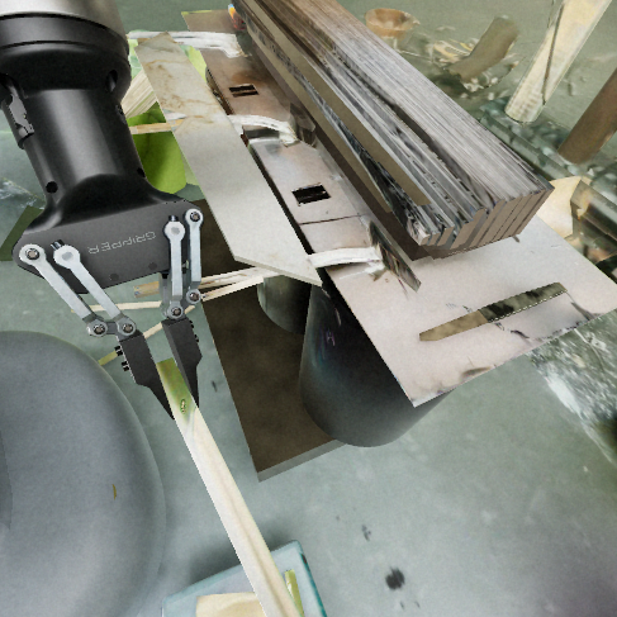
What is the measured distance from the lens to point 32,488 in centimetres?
47.2

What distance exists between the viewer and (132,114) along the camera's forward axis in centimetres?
94.3

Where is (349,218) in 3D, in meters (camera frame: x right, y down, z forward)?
(0.048, -0.106, 0.428)

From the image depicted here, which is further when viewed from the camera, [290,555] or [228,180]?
[290,555]

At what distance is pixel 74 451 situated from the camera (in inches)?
19.82

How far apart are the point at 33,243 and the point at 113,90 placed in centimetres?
8.3

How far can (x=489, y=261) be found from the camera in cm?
39.4

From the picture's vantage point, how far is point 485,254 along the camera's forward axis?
401 millimetres

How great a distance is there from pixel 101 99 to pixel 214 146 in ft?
0.850

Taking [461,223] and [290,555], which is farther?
[290,555]

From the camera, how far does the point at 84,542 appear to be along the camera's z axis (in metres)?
0.449

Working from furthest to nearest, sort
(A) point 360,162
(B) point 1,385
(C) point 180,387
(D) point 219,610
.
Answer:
(B) point 1,385 → (D) point 219,610 → (A) point 360,162 → (C) point 180,387

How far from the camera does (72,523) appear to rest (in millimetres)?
457

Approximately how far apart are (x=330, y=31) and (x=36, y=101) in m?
0.397

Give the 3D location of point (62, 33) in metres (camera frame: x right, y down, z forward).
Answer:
(-0.101, -0.113, 0.149)

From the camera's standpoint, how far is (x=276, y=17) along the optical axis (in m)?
0.507

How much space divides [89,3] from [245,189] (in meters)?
0.229
